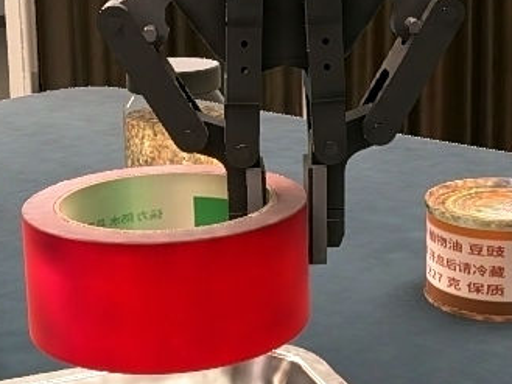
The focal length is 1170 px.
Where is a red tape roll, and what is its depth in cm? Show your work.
Location: (126, 311)
Edges: (25, 273), (309, 266)
Size in pixels = √((309 - 25)² + (273 - 266)²) = 284 px
Physical size ≈ 9.8 cm
Depth = focal length × physical size / size in pixels = 1170 × 9.8 / 284 = 40.4 cm
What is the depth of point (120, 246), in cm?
37.7
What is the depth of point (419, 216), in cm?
79.5
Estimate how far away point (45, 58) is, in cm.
162.1
